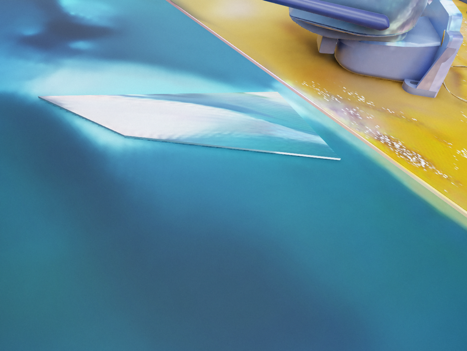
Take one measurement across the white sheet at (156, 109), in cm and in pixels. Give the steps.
True span ≈ 23.7 cm
Edge pixels: (38, 97), (310, 126)
Span in pixels = sqrt((310 - 38)^2 + (126 - 97)^2) = 274 px
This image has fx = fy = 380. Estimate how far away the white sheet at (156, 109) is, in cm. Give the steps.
Distance = focal length * true span / span in pixels = 380 * 23.7 / 274 = 32.9 cm
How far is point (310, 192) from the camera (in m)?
0.298
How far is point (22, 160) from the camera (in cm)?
28.0
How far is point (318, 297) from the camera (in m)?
0.240
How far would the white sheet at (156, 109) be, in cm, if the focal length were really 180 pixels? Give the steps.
Distance = focal length * true span / span in pixels = 180 * 23.7 / 274 = 15.6 cm
